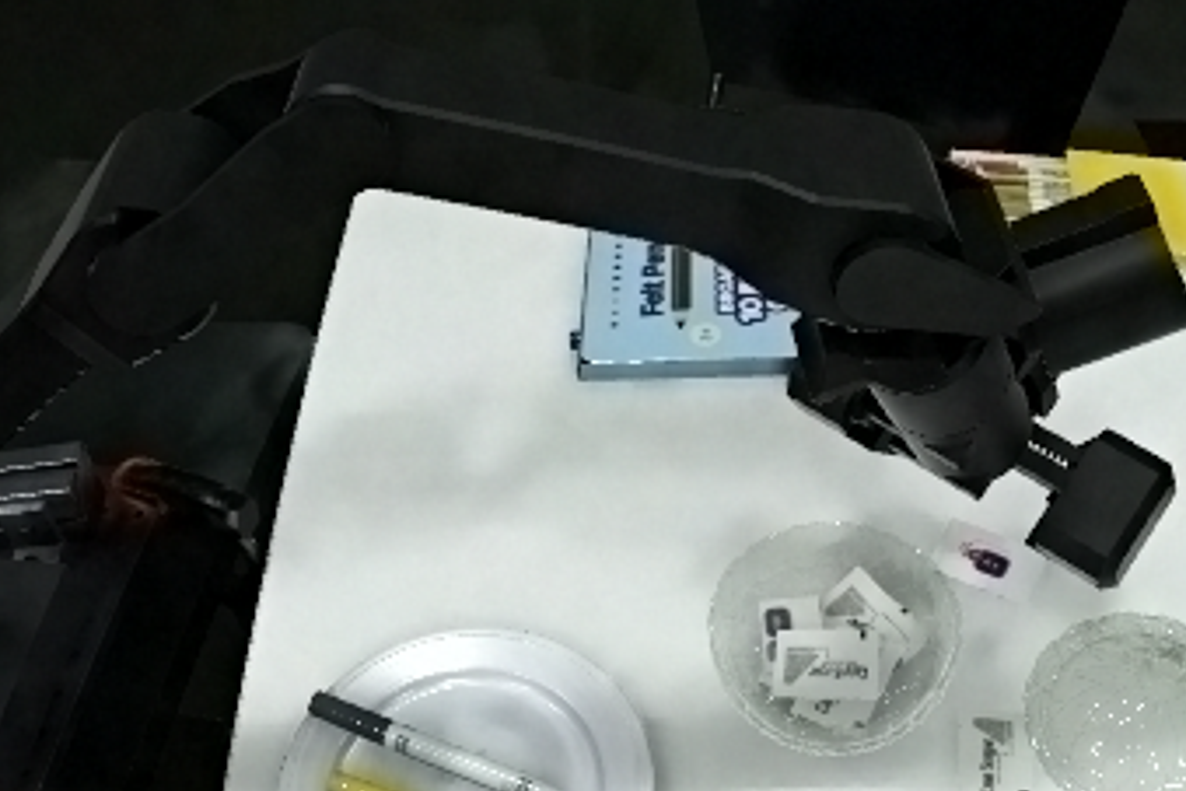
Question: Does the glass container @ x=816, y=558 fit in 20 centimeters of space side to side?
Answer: Yes.

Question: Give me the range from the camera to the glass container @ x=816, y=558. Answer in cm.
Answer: 68.1

